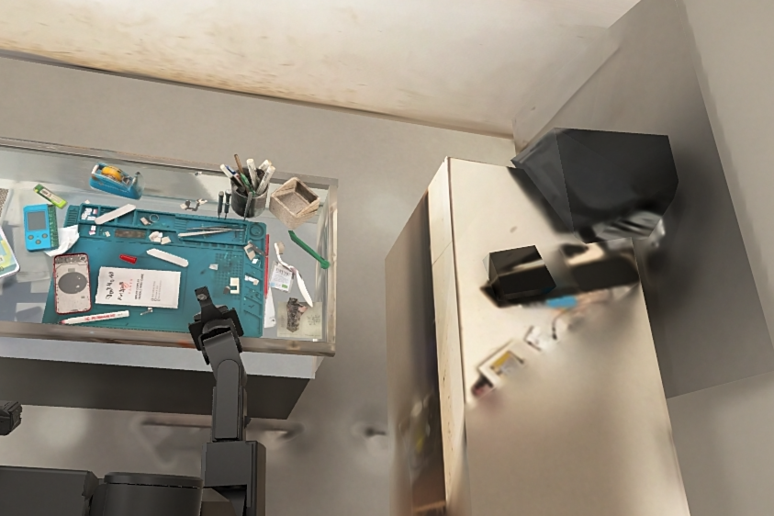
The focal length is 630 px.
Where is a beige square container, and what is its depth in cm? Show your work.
Position in the image: (293, 203)
Opposite edges: (277, 188), (310, 218)
Apparent span = sqrt((310 - 277)^2 + (218 - 188)^2) = 45 px
Actual span ≈ 11.3 cm
Distance from the camera = focal length * actual span / apparent span = 630 * 11.3 / 45 = 158.2 cm
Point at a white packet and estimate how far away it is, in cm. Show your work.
Position in the image: (159, 283)
Opposite edges: (98, 285), (178, 290)
Apparent span = sqrt((178 - 98)^2 + (290 - 285)^2) = 80 px
Actual span ≈ 17.4 cm
Distance from the camera = focal length * actual span / apparent span = 630 * 17.4 / 80 = 137.0 cm
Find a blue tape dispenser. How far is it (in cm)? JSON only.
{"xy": [123, 185], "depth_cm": 149.8}
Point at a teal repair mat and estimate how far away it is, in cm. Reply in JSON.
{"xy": [110, 248], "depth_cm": 145.1}
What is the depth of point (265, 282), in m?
1.500
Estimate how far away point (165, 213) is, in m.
1.513
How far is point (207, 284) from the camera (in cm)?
147.0
